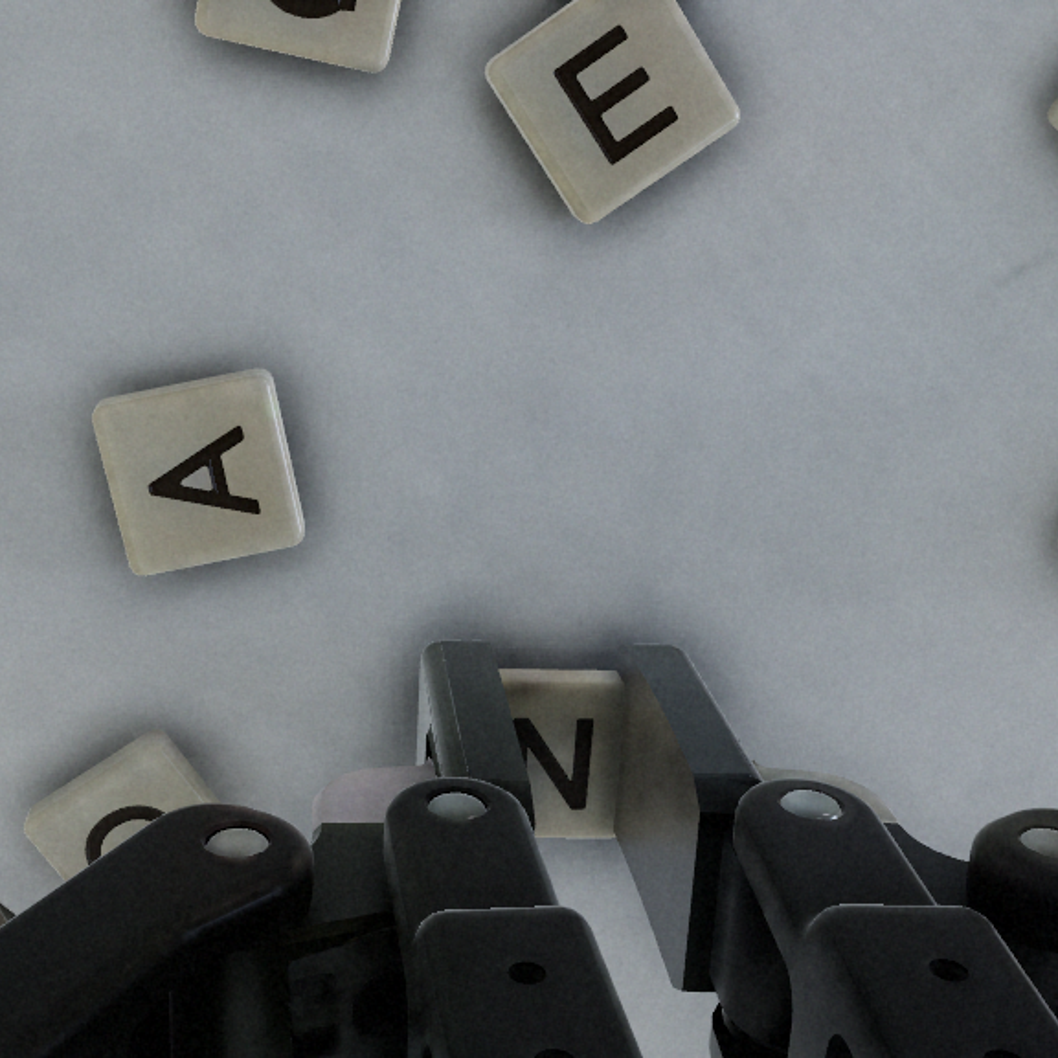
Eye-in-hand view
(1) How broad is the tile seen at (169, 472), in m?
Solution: about 0.019 m
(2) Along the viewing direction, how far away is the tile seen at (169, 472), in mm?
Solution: about 162 mm
